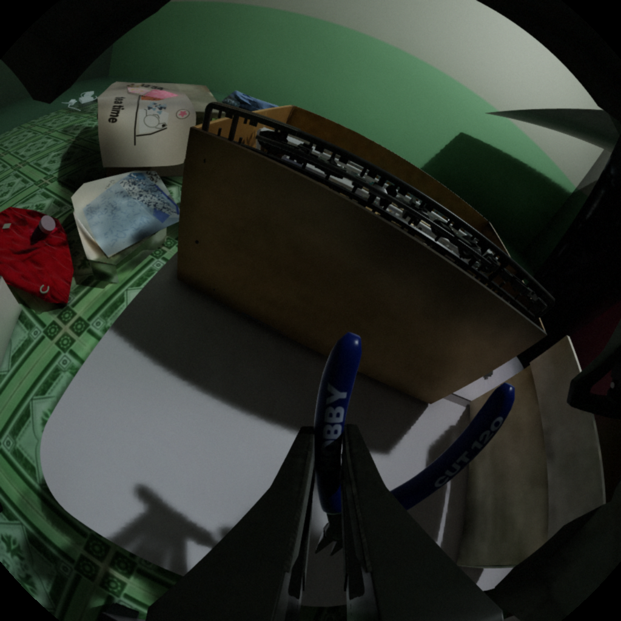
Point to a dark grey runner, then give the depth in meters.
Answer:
[467,242], 0.139 meters

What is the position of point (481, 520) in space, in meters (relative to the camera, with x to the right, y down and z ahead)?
(0.171, 0.210, 0.181)

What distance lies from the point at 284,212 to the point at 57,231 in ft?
2.357

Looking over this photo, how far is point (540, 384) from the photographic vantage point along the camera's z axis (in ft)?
0.660

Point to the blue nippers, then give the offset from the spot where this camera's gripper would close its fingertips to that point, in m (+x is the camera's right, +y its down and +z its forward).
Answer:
[328, 467], offset (0.000, 0.011, -0.006)

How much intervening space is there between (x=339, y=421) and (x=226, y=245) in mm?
165

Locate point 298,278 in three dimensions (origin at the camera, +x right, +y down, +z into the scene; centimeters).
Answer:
(-0.9, -2.3, 20.2)

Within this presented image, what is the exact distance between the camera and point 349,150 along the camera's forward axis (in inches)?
11.87

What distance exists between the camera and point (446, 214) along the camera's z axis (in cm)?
13.8

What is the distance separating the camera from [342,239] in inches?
6.42

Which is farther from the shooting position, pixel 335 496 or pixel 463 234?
pixel 463 234

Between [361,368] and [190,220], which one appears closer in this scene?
[190,220]

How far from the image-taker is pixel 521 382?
0.773 feet

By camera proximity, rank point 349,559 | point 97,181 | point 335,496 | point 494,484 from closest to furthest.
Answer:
point 349,559
point 335,496
point 494,484
point 97,181

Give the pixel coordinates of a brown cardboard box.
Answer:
(349, 260)

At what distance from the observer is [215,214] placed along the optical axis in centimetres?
18.4

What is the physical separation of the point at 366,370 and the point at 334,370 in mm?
198

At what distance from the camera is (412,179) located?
1.001 feet

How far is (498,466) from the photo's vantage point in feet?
0.674

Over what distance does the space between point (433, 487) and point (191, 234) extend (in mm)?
234
